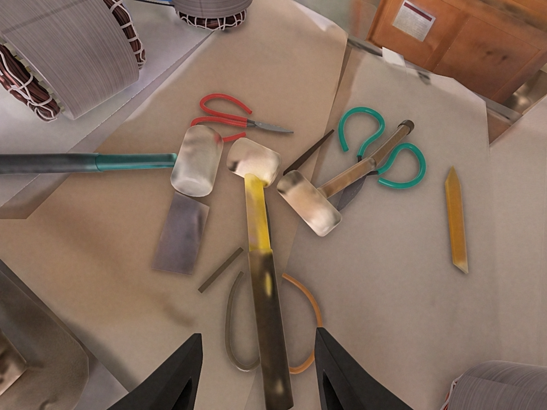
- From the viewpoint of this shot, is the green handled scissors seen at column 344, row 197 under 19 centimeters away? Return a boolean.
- false
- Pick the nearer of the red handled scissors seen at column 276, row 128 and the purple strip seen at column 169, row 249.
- Going with the purple strip.
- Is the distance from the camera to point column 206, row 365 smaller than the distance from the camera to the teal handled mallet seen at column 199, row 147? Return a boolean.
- true
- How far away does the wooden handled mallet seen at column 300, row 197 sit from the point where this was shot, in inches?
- I'd estimate 11.7 inches.
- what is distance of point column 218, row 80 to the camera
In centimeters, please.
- It's roughly 42.0 centimeters from the lens.
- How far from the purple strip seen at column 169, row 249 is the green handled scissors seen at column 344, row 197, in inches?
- Roughly 9.1 inches in a straight line.
